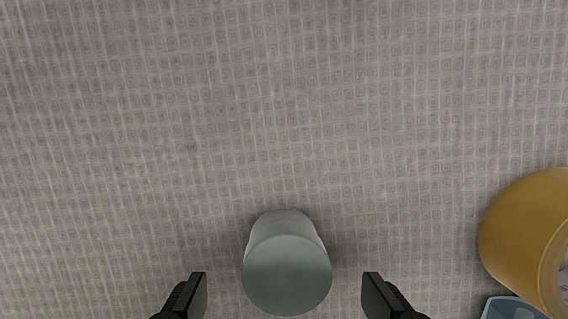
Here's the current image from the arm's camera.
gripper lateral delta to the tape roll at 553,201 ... Right by 15.8 cm.
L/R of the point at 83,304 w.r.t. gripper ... Left.
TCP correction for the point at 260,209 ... Left by 1.5 cm, then up by 2.7 cm.
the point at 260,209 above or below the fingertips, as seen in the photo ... Above.
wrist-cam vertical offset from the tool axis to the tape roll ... Up by 4.3 cm.
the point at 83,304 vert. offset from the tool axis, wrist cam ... Down by 5.2 cm.
